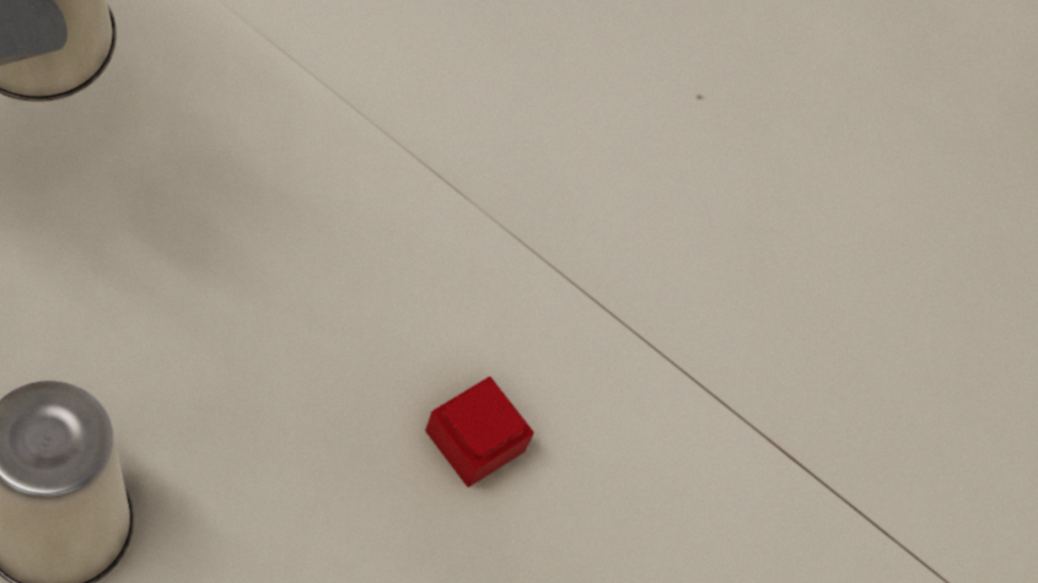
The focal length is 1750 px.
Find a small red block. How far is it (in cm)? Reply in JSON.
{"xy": [476, 447], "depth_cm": 71.9}
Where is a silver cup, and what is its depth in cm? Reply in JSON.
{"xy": [75, 487], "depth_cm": 62.1}
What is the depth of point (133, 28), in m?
0.822
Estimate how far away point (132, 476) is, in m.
0.714
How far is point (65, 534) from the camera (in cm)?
64.6
